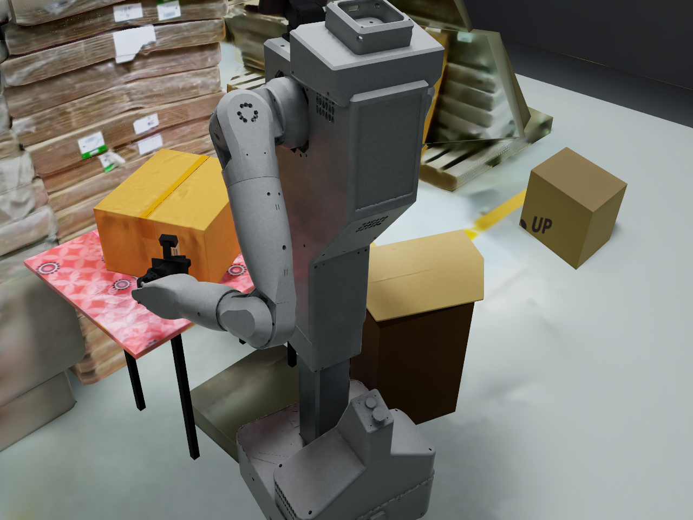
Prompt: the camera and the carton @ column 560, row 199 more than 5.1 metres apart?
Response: no

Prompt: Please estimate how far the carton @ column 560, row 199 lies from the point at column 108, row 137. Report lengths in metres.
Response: roughly 2.25 metres

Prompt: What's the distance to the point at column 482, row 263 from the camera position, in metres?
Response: Close to 2.42 metres.

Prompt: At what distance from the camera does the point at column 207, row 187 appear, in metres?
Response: Close to 2.06 metres.

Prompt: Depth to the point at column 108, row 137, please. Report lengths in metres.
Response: 2.26 metres or so.

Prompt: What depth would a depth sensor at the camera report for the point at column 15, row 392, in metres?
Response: 2.36 metres, roughly.

